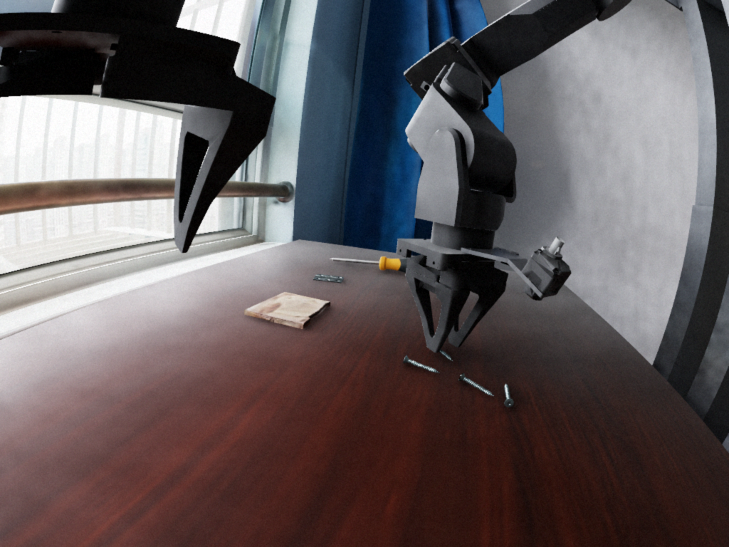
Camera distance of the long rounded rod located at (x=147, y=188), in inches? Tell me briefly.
Close to 15.5 inches.
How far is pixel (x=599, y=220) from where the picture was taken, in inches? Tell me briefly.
About 52.6 inches from the camera.
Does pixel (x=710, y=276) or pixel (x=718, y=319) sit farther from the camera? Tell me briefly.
Pixel (x=710, y=276) is further.
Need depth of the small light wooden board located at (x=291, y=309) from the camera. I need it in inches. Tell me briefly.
The small light wooden board located at (x=291, y=309) sits about 14.5 inches away.
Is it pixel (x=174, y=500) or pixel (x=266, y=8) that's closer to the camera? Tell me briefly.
Should be pixel (x=174, y=500).
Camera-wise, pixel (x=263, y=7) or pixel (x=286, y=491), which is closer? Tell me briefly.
Pixel (x=286, y=491) is closest.
